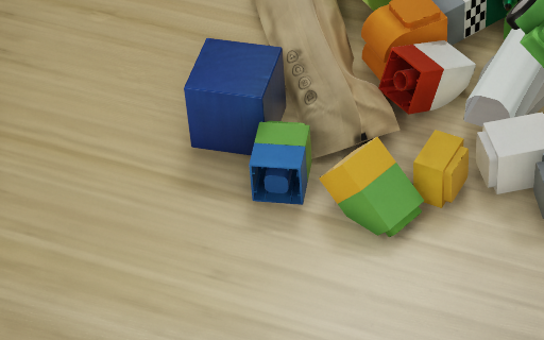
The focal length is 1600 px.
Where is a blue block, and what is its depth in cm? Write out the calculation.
Pixel: (234, 99)
Edges: (228, 152), (242, 42)
Apparent span = sqrt((242 - 228)^2 + (152 - 42)^2) = 111 px
True span ≈ 7.1 cm
Distance = focal length * true span / apparent span = 1600 * 7.1 / 111 = 102.3 cm
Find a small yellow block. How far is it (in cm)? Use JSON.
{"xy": [443, 173], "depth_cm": 95.6}
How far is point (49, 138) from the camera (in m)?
1.042
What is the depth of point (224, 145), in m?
1.017
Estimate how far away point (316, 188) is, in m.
0.994
